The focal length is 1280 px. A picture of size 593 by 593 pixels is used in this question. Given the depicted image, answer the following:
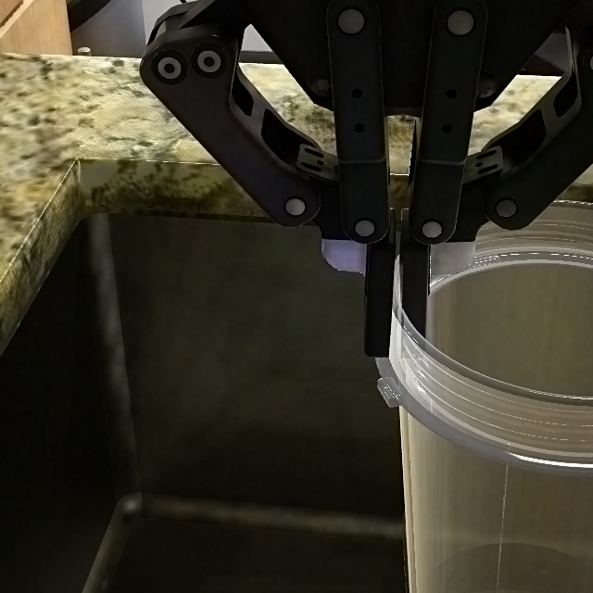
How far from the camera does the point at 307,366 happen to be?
1.523 ft

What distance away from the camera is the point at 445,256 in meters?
0.33

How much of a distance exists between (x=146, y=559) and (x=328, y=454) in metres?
0.08

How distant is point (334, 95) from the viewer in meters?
0.30

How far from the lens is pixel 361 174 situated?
1.037ft

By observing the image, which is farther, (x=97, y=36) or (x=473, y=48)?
(x=97, y=36)

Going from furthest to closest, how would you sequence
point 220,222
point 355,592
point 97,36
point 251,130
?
point 97,36 → point 355,592 → point 220,222 → point 251,130

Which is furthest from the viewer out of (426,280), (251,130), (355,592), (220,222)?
(355,592)

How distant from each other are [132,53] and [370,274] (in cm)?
99.2

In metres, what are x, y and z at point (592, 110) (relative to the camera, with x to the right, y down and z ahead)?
(0.070, -0.044, 0.303)

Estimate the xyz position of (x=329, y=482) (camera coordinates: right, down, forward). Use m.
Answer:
(0.013, 0.072, 0.494)

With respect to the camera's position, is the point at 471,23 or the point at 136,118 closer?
the point at 471,23

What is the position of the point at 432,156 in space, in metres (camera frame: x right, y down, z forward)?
(0.033, -0.034, 0.308)

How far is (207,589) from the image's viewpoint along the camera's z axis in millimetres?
480

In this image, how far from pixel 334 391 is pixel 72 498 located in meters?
0.10

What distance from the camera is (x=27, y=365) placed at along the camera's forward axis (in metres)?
0.40

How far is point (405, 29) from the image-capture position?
29.7cm

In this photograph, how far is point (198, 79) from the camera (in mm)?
304

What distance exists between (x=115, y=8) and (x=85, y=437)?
2.723 feet

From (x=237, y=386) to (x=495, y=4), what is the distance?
219 mm

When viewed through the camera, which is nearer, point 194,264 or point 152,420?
point 194,264

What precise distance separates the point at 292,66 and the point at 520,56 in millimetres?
54

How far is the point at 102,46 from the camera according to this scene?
119.9 cm
